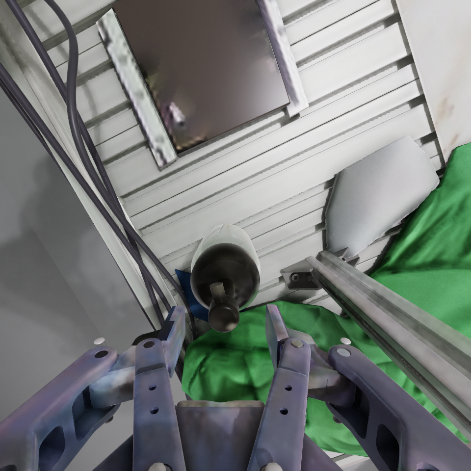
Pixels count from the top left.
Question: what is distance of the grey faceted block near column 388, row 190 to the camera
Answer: Around 26.8 cm

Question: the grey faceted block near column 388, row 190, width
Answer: Around 9.3 cm

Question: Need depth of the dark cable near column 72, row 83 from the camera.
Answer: Around 16.7 cm

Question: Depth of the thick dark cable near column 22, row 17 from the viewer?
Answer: Around 18.3 cm

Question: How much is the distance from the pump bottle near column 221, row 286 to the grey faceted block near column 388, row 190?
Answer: Around 24.0 cm

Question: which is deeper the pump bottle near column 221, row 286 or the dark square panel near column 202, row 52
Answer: The dark square panel

